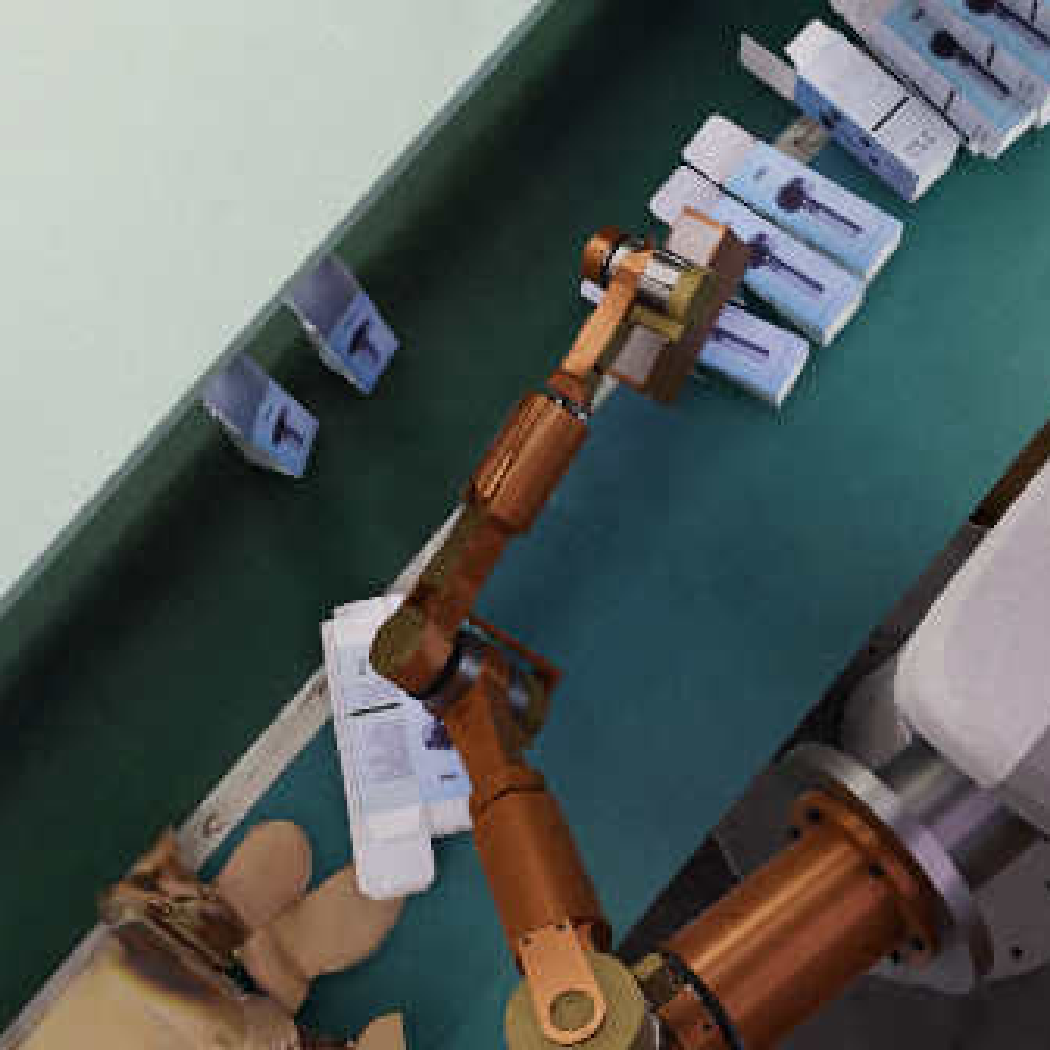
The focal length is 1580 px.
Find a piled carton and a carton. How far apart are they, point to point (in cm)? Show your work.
Piled carton: pixel (1032, 57), depth: about 137.1 cm
Carton: pixel (801, 301), depth: about 146.7 cm
Gap across the image: about 27.1 cm
Depth gap = 146.7 - 137.1 = 9.6 cm
Straight-line distance = sqrt(gap across the image^2 + depth gap^2) = sqrt(27.1^2 + 9.6^2) = 28.8 cm
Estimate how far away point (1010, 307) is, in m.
1.509
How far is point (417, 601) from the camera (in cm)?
118.3
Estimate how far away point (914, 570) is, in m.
1.464
